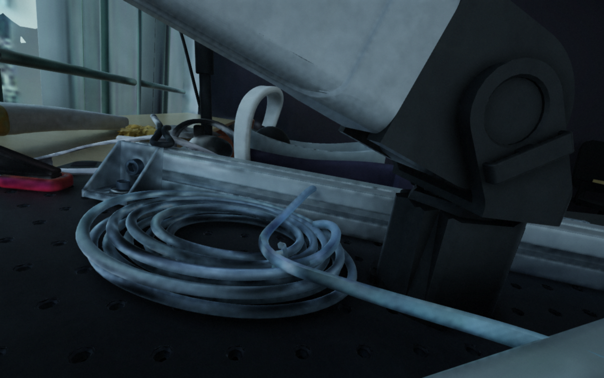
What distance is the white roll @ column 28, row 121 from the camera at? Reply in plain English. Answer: In this image, the depth of the white roll @ column 28, row 121 is roughly 0.543 m.
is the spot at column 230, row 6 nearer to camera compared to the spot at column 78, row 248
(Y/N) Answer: Y
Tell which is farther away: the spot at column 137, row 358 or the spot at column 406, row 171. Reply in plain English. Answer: Of the pair the spot at column 137, row 358 and the spot at column 406, row 171, the one farther out is the spot at column 406, row 171.
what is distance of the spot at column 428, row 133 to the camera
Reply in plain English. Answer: The distance between the lens and the spot at column 428, row 133 is 0.106 m.
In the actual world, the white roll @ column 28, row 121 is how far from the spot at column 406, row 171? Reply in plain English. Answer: The vector from the white roll @ column 28, row 121 to the spot at column 406, row 171 has a length of 0.706 m.
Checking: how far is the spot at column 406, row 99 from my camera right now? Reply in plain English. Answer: The depth of the spot at column 406, row 99 is 0.101 m.
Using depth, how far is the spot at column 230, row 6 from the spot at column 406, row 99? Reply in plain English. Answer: From the spot at column 230, row 6 to the spot at column 406, row 99 it is 0.069 m.
